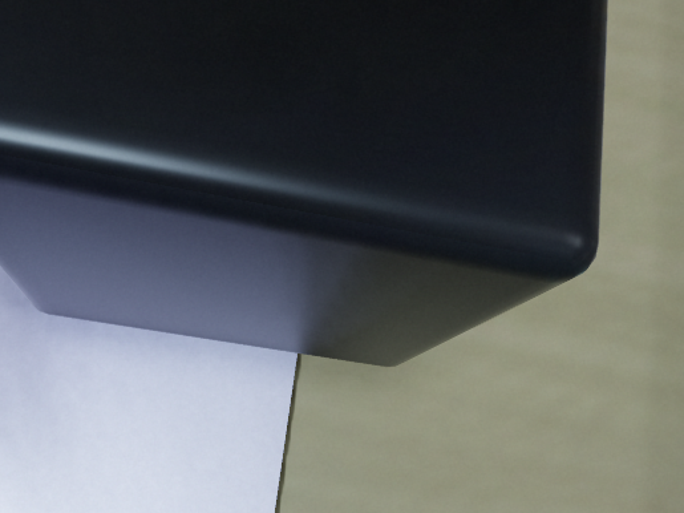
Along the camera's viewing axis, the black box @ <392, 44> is 117 mm out.
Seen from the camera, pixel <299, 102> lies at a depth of 111 mm.
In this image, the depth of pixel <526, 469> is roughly 231 mm.
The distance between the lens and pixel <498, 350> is 238 mm.
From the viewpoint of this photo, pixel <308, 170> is 109 mm away.
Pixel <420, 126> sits 114 mm from the camera.
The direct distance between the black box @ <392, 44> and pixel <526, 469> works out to 154 mm.
